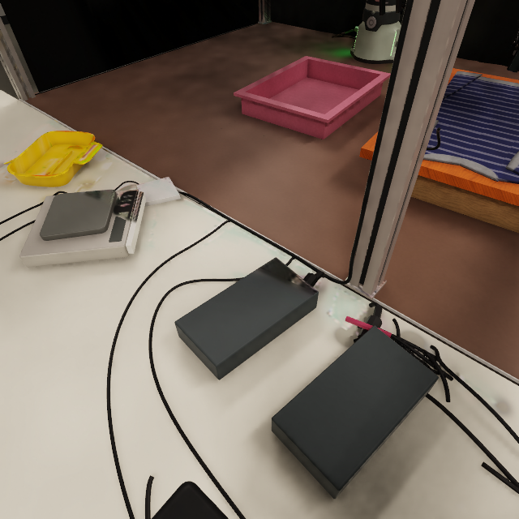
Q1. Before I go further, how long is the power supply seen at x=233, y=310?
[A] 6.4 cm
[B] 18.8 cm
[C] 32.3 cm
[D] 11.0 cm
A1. B

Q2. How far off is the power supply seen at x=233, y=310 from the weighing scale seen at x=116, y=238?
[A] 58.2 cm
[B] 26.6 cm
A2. B

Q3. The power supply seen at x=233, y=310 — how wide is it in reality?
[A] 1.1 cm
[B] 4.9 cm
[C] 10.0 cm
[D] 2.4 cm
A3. C

